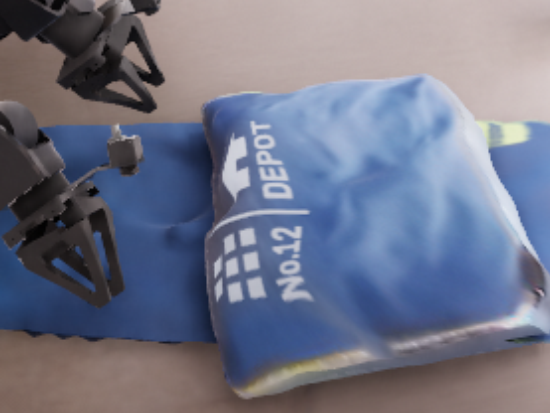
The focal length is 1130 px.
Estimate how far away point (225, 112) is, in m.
1.182
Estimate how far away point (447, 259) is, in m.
1.019
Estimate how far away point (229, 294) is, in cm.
101.6
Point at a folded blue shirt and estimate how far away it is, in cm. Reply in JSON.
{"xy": [362, 213], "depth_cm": 104.4}
